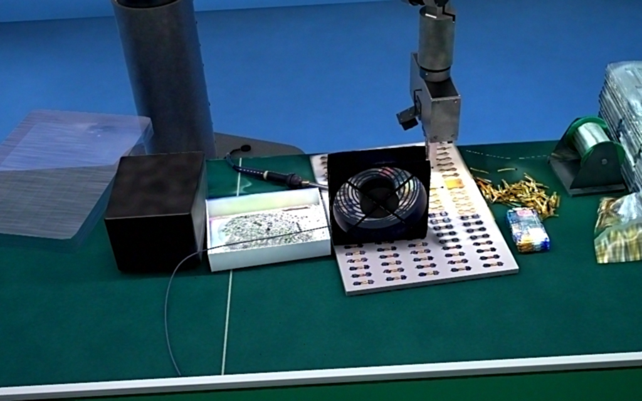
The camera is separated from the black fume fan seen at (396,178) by 107.2cm.
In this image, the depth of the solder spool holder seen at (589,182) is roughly 118.1cm.
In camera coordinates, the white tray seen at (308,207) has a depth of 118.8cm.
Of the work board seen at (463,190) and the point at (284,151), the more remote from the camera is the point at (284,151).
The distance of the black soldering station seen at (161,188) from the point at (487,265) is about 47.0cm.
